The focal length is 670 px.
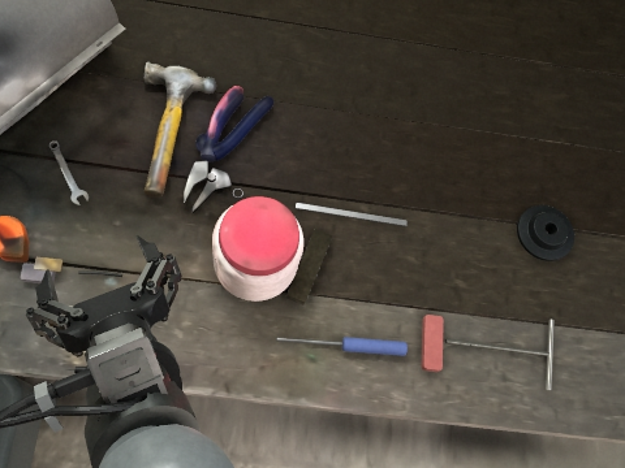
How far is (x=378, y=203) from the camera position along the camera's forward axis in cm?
99.2

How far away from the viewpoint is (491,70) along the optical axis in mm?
1099

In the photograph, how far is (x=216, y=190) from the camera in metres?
0.96

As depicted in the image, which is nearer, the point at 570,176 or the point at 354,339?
the point at 354,339

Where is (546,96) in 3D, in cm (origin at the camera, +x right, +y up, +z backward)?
(38.1, 22.4, -109.5)

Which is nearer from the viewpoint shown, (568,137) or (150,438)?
(150,438)

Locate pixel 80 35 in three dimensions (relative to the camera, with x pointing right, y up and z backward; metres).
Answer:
(-0.311, 0.265, -0.901)

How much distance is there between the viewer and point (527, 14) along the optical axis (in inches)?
45.27

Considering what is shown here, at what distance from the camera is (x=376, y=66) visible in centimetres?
107.4

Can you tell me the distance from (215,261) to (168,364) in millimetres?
345

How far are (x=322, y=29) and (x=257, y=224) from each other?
1.381 feet

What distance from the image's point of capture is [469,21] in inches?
44.46

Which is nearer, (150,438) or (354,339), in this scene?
(150,438)

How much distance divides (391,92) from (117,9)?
447mm

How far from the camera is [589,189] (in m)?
1.04

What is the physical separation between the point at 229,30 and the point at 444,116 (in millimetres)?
365

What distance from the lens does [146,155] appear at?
0.97 m
